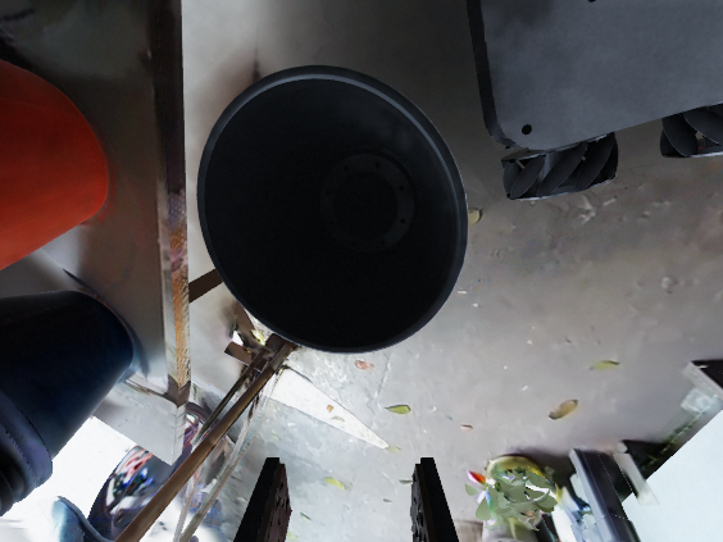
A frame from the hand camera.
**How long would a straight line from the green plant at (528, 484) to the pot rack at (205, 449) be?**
1.050 m

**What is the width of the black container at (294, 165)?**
0.291 m

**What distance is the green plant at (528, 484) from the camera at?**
1.024 m

